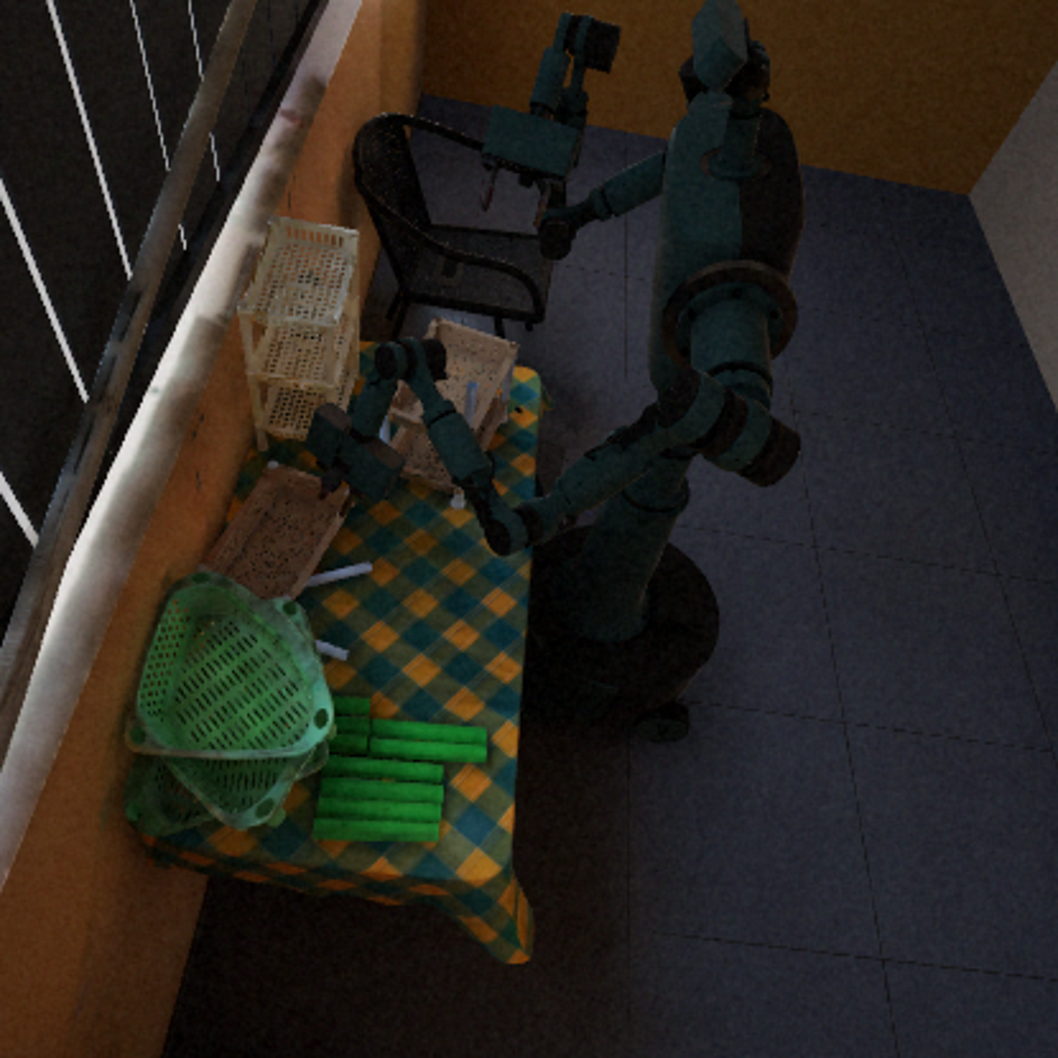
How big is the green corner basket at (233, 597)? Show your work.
True size ≈ 25.7 cm
Edge pixels: (140, 665), (321, 665)
Size in the image = 321 - 140 = 181 px
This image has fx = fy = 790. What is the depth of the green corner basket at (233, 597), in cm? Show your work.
Depth = focal length · true size / size in the image = 790 · 25.7 / 181 = 112.2 cm
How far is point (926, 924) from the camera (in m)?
1.87
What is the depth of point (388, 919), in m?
1.72
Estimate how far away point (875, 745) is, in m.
2.11
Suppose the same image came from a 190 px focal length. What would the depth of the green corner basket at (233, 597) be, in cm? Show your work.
Depth = focal length · true size / size in the image = 190 · 25.7 / 181 = 27.0 cm
